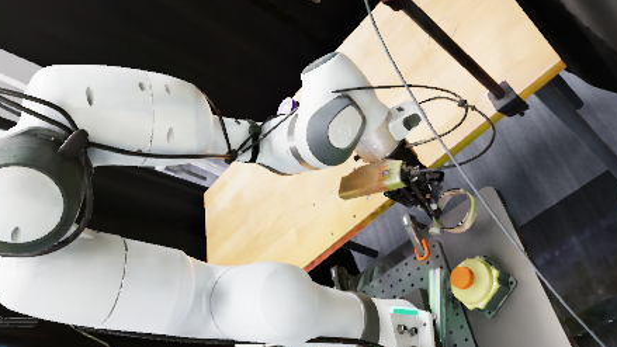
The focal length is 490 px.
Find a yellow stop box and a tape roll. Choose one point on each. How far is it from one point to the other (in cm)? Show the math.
Yellow stop box: at (478, 283), depth ~ 83.6 cm
Tape roll: at (470, 214), depth ~ 85.6 cm
Difference across the image ~ 11.8 cm
Depth difference = 85.6 - 83.6 = 2.0 cm
Distance = sqrt(difference across the image**2 + depth difference**2) = sqrt(11.8**2 + 2.0**2) = 12.0 cm
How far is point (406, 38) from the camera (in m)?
1.25
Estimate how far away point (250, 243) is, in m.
1.48
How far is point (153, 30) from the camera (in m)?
1.54
